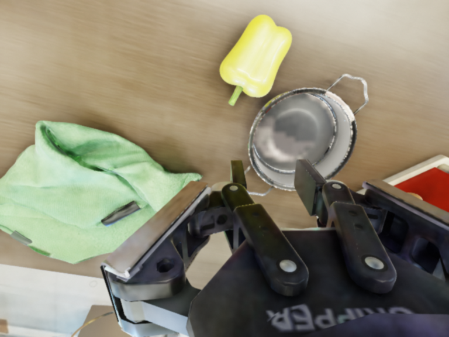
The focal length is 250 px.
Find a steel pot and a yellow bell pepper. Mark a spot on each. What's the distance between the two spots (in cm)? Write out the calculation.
Steel pot: at (291, 126), depth: about 25.1 cm
Yellow bell pepper: at (256, 78), depth: about 18.9 cm
Gap in the image plane: about 5.0 cm
Depth gap = 25.1 - 18.9 = 6.2 cm
Straight-line distance = sqrt(gap in the image plane^2 + depth gap^2) = sqrt(5.0^2 + 6.2^2) = 8.0 cm
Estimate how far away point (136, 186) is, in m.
0.239
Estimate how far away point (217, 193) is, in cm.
13.1
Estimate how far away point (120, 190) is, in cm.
26.3
